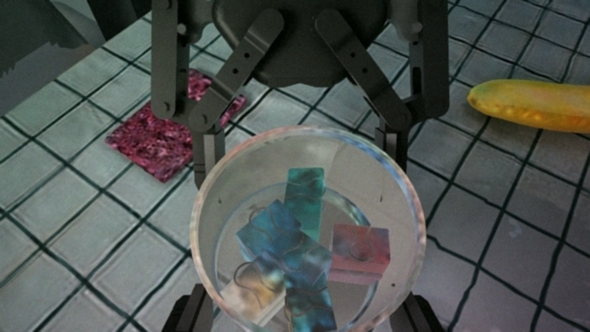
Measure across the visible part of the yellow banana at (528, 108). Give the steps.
True size: about 3.3 cm
Edges: (527, 125), (531, 80)
Size in pixels = sqrt((531 - 527)^2 + (125 - 80)^2) = 45 px
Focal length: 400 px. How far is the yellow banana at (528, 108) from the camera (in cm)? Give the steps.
Depth = focal length * true size / size in pixels = 400 * 3.3 / 45 = 29.3 cm
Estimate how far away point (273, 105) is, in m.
0.316
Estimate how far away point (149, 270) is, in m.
0.243
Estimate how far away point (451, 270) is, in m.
0.247
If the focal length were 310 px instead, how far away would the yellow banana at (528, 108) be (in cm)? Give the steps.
Depth = focal length * true size / size in pixels = 310 * 3.3 / 45 = 22.7 cm
